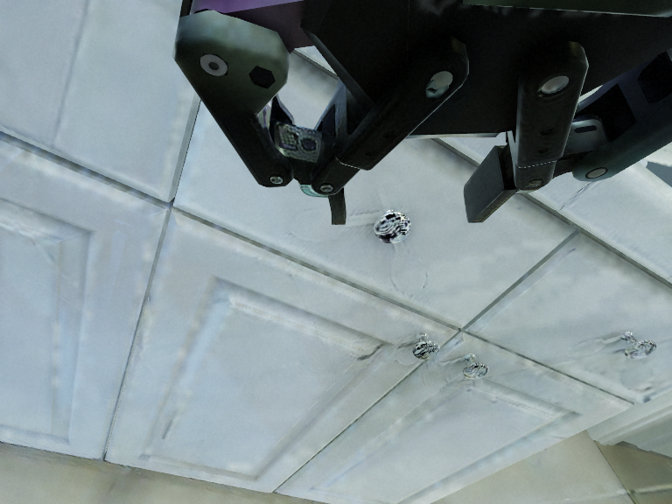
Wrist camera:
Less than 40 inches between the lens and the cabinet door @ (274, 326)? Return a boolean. true
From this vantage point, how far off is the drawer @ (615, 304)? It's 13.4 inches away.
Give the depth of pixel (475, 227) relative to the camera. Roughly 11.3 inches from the viewpoint.
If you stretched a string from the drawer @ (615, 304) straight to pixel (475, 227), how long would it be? That's roughly 8.1 inches.
